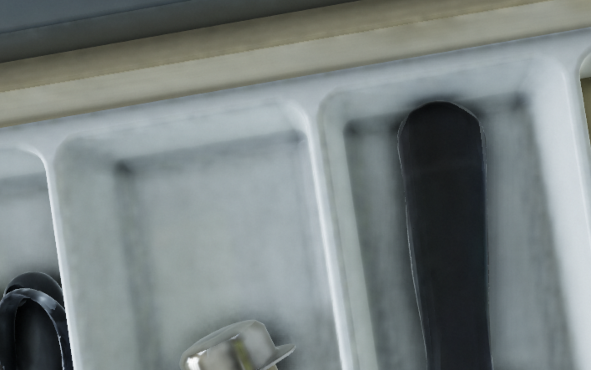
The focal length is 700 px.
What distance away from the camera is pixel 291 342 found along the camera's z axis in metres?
0.295

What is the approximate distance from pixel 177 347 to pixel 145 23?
147mm

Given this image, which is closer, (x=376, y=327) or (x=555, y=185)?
(x=555, y=185)

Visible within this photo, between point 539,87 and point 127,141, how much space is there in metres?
0.161

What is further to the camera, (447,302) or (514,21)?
(447,302)

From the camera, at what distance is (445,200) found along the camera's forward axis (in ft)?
0.871

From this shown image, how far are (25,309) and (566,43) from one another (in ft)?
0.766

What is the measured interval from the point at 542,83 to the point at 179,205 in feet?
0.517

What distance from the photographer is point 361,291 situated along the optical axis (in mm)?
273

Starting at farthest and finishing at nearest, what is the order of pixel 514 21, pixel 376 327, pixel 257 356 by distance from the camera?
1. pixel 376 327
2. pixel 257 356
3. pixel 514 21

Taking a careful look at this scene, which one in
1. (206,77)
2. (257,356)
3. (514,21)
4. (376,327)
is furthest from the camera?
(376,327)

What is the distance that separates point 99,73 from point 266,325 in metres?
0.127

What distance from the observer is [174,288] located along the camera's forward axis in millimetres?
304

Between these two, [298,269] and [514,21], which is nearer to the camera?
[514,21]

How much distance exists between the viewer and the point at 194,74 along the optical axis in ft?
0.783

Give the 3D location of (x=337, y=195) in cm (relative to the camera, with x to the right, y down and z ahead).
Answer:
(1.6, 0.4, 25.8)

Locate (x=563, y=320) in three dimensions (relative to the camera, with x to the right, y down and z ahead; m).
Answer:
(0.109, 0.055, 0.273)

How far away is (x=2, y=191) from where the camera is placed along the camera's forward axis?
0.317 metres

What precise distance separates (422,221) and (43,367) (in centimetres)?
16.3

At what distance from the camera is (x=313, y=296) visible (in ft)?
0.966

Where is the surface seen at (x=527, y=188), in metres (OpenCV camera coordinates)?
(0.096, 0.001, 0.283)

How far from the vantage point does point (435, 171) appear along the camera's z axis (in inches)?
10.57

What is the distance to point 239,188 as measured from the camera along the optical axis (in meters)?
0.302
